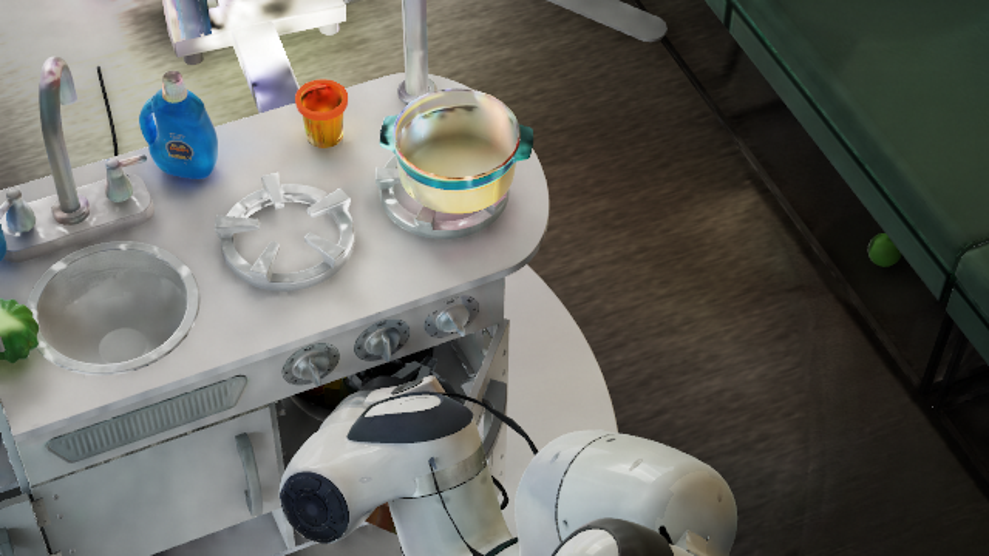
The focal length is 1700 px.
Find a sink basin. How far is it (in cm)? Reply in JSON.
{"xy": [108, 311], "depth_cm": 169.8}
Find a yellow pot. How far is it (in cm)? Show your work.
Pixel: (473, 142)
Edge pixels: (400, 181), (516, 117)
Size in pixels = √((516 − 400)² + (181 − 117)²) = 132 px
True size ≈ 13.2 cm
Distance = focal length × true size / size in pixels = 1700 × 13.2 / 132 = 170.0 cm
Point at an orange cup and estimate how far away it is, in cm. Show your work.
Pixel: (323, 96)
Edge pixels: (321, 79), (321, 147)
Size in pixels = 147 − 79 = 68 px
True size ≈ 7.1 cm
Distance = focal length × true size / size in pixels = 1700 × 7.1 / 68 = 177.5 cm
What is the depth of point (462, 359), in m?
1.885
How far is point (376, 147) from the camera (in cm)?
177.7
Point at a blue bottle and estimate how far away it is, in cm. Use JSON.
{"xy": [176, 152], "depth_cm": 171.0}
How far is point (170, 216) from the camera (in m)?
1.710
